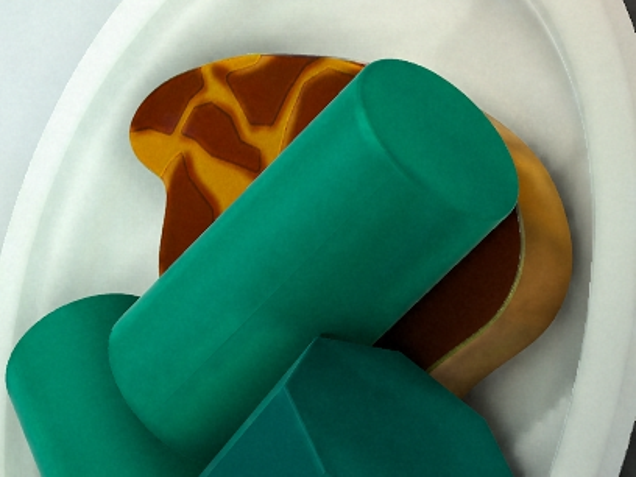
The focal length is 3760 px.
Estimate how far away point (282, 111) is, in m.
0.566
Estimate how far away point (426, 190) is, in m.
0.505
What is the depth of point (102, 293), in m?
0.607
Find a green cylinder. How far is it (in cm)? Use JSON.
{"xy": [307, 215], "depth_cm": 51.4}
